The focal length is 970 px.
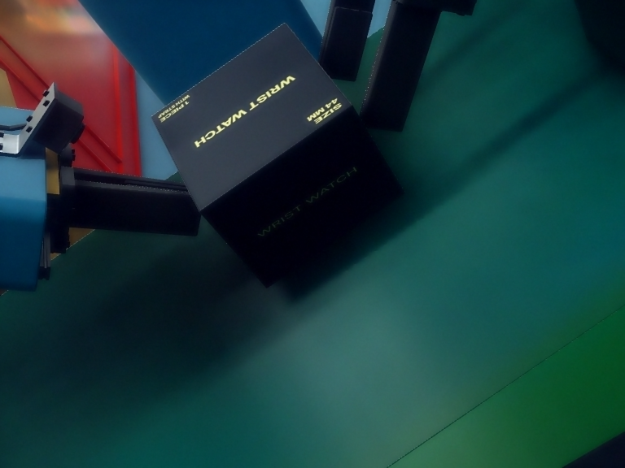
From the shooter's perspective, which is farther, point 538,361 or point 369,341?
point 369,341

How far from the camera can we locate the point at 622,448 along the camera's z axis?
0.338 metres

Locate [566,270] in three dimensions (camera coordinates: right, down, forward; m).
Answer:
(0.125, 0.018, 0.476)

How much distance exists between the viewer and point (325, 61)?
1.808ft

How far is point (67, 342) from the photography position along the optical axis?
1.984ft

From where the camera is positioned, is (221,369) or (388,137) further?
(388,137)

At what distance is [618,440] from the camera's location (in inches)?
13.38

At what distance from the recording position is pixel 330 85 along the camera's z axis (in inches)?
19.26

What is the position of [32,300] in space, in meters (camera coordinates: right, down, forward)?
(-0.186, 0.044, 0.644)

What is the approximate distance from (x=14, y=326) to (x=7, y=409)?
0.065 metres

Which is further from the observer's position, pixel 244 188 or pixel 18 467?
pixel 18 467

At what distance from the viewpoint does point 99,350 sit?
58.8 centimetres

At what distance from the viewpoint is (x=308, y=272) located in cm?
55.0

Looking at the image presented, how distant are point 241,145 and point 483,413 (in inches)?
7.01

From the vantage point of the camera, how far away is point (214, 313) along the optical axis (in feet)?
1.850

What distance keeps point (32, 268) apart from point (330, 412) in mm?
162

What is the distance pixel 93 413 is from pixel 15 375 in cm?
7.8
